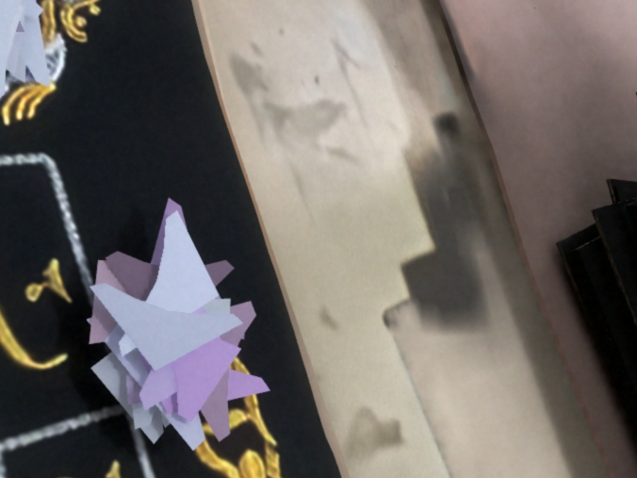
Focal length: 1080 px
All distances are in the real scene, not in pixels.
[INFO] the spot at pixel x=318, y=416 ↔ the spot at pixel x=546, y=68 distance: 33.9 centimetres
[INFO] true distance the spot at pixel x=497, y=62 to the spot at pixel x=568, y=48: 10.7 centimetres
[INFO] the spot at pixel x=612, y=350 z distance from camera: 56.9 centimetres
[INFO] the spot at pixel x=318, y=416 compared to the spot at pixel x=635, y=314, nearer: The spot at pixel x=318, y=416
